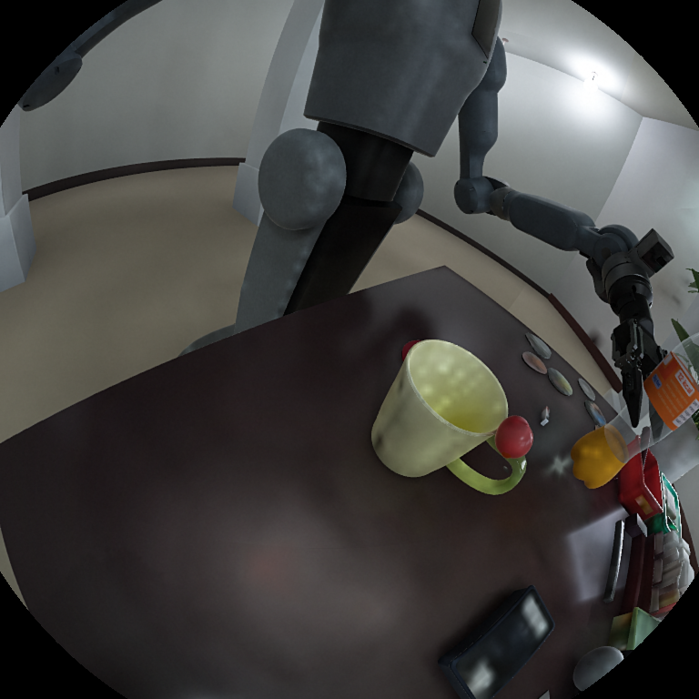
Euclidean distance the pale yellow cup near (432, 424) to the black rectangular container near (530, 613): 20.6 cm
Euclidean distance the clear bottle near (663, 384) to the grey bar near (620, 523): 26.7 cm
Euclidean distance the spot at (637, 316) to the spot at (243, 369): 45.0 cm
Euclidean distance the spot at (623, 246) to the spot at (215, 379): 55.1 cm
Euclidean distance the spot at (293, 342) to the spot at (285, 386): 6.4 cm
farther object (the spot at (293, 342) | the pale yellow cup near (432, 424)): the spot at (293, 342)
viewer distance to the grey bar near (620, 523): 22.5 cm
